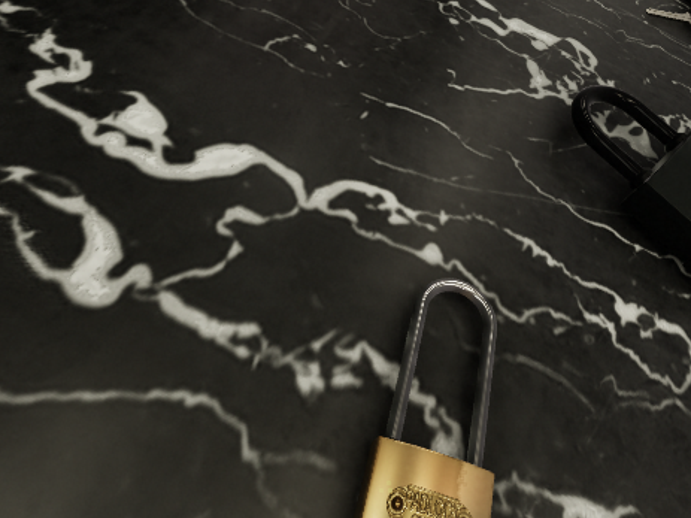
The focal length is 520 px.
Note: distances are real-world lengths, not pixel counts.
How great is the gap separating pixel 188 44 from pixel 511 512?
0.172m

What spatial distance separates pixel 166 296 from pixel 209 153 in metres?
0.047

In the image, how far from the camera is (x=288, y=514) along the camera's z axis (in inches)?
4.85

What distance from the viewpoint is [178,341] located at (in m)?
0.135

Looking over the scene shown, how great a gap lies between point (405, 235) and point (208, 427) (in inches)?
2.99

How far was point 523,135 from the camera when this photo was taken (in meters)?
0.197

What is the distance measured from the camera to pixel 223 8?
0.629 feet

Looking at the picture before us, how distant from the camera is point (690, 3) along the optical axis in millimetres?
280

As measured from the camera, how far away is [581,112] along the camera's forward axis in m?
0.190

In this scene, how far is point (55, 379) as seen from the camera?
0.412 ft

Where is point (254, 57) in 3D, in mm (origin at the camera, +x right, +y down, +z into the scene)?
(-32, -73, 184)

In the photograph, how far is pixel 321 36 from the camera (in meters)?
0.197

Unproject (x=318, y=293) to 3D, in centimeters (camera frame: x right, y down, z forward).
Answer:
(-0.6, 0.8, 14.8)

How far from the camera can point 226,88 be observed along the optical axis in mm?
174

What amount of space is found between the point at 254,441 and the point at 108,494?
1.17 inches

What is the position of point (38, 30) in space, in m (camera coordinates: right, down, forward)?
(-0.096, -0.073, 0.168)

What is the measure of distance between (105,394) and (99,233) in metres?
0.041

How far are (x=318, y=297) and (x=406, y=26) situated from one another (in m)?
0.132
